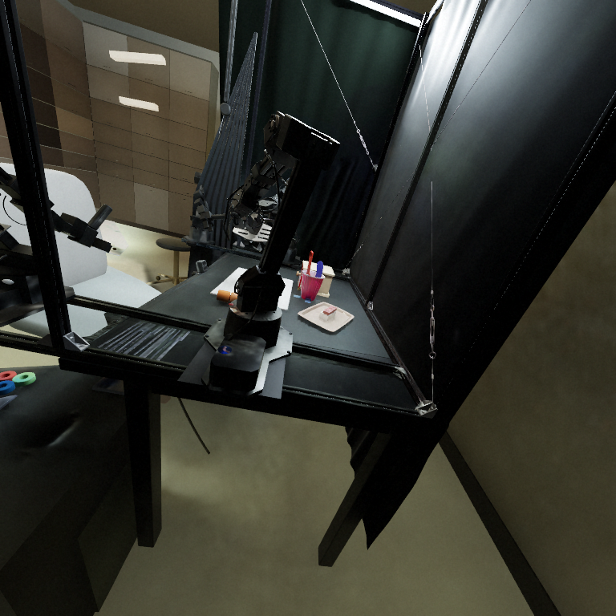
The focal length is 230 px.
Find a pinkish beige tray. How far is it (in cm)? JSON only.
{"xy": [312, 315], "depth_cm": 86.2}
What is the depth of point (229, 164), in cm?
127.0
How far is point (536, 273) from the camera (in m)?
0.372
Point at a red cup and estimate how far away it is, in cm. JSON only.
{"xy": [310, 289], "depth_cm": 95.9}
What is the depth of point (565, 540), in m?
0.817
